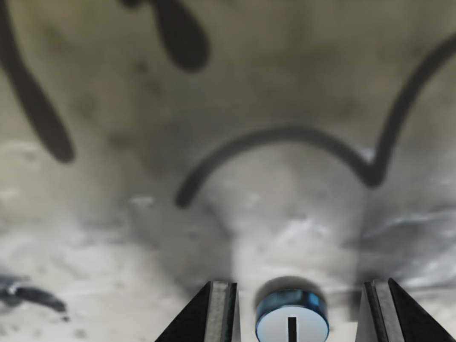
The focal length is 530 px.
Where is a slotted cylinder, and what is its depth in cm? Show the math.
Position in the image: (296, 329)
Opposite edges: (254, 322), (329, 322)
Apparent span = 329 - 254 = 75 px
Physical span ≈ 1.7 cm
Depth = focal length * physical span / apparent span = 530 * 1.7 / 75 = 12.0 cm
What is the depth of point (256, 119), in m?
0.097
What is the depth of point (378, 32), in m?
0.088
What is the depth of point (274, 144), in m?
0.100
